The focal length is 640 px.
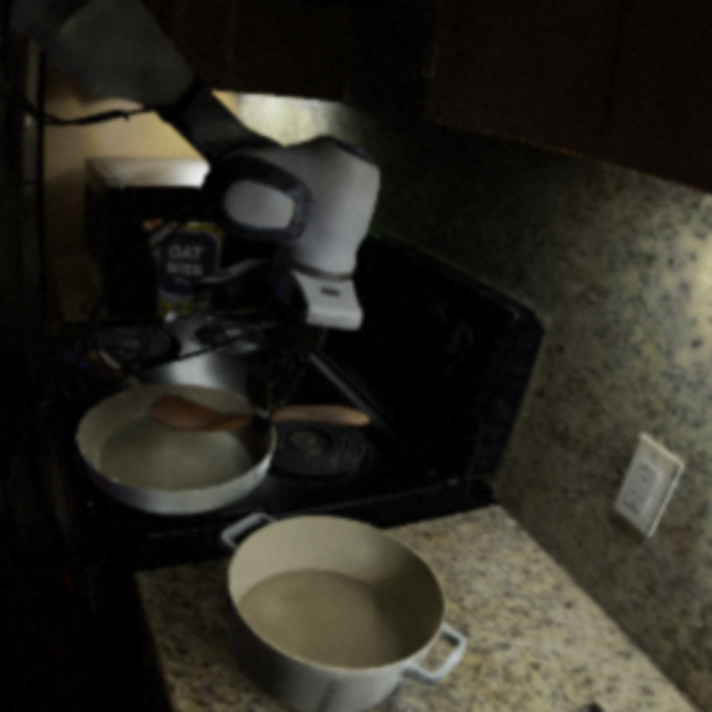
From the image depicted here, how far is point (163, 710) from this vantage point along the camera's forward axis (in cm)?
66.4

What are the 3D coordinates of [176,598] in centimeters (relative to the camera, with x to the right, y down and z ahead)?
(-22.0, 30.5, 74.2)

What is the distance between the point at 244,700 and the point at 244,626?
4.22 inches

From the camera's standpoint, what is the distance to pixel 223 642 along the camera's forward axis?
69.2 centimetres

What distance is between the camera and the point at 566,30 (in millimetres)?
492

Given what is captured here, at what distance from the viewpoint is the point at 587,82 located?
0.484 metres

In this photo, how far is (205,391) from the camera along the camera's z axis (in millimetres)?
1007

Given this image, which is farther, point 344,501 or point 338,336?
point 338,336

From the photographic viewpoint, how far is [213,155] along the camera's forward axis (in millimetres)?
719

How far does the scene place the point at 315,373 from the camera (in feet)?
4.215

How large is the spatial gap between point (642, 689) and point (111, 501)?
75.8cm

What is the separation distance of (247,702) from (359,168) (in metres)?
0.577

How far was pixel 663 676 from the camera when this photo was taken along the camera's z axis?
72.8 centimetres

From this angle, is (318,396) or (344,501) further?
(318,396)

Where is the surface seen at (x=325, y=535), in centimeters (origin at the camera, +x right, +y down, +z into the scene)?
(-3.5, 22.6, 78.8)

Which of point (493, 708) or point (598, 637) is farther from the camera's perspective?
point (598, 637)

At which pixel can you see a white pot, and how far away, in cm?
(365, 626), 72.6 cm

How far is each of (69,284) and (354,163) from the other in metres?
1.390
